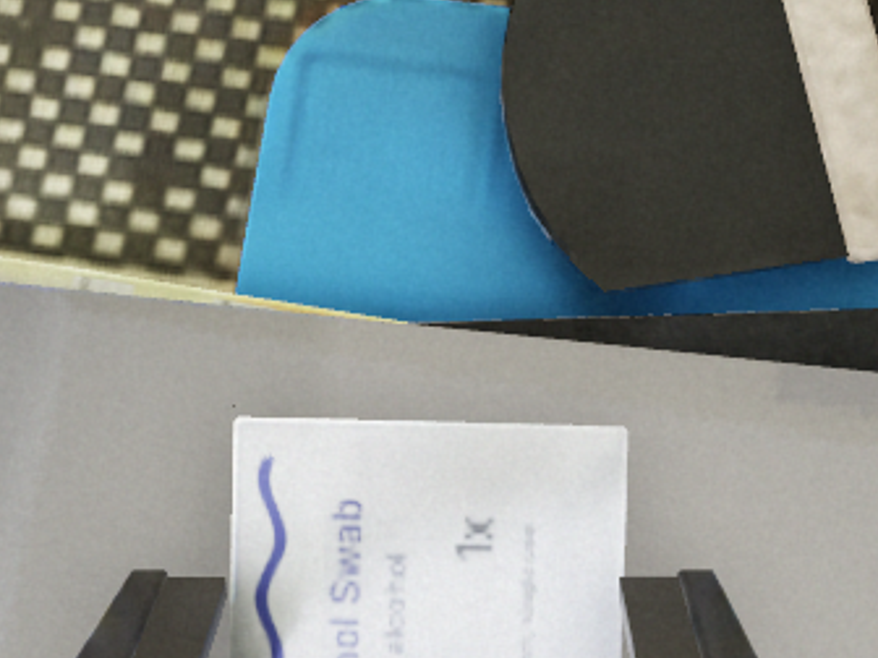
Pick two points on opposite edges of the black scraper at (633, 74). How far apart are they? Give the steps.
Physical size ≈ 6.0 cm
Edges: (502, 110), (869, 10)
Size in the image = sqrt((869 - 502)^2 + (110 - 10)^2) = 380 px
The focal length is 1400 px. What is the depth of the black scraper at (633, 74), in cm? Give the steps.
Distance = focal length * physical size / size in the image = 1400 * 6.0 / 380 = 22.1 cm
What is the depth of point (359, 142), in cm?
22.1
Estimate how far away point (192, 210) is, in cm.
22.2
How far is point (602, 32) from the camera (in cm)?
21.9
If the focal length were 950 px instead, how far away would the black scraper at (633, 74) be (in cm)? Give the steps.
Distance = focal length * physical size / size in the image = 950 * 6.0 / 380 = 15.0 cm
